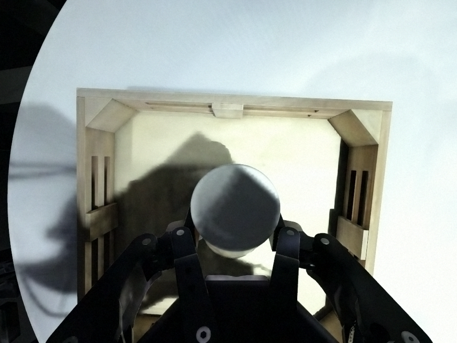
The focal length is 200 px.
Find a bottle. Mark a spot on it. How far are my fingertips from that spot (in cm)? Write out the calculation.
Where the fingertips would meet: at (233, 203), depth ≈ 16.6 cm
Bottle: at (234, 206), depth ≈ 11.9 cm
Ahead = object depth - fingertip depth = 11.9 - 16.6 = -4.7 cm
Right of the fingertips ≈ -0.1 cm
Down from the fingertips ≈ -0.6 cm
Straight-line distance = √(ahead² + right² + down²) = √((-4.7)² + (-0.1)² + (-0.6)²) = 4.7 cm
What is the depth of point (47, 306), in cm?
26.6
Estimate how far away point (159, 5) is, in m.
0.23
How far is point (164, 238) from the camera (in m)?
0.12
